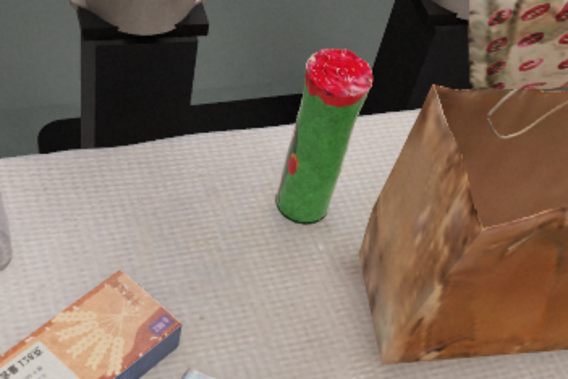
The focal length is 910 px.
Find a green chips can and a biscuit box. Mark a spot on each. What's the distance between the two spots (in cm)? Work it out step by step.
Green chips can: at (326, 133), depth ≈ 95.9 cm
Biscuit box: at (57, 360), depth ≈ 87.4 cm
Offset in the image plane ≈ 35.4 cm
Depth offset = 95.9 - 87.4 = 8.5 cm
Total distance = sqrt(offset in the image plane^2 + depth offset^2) = sqrt(35.4^2 + 8.5^2) = 36.4 cm
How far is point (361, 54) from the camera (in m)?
2.419
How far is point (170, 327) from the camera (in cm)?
91.5
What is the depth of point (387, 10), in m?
2.544
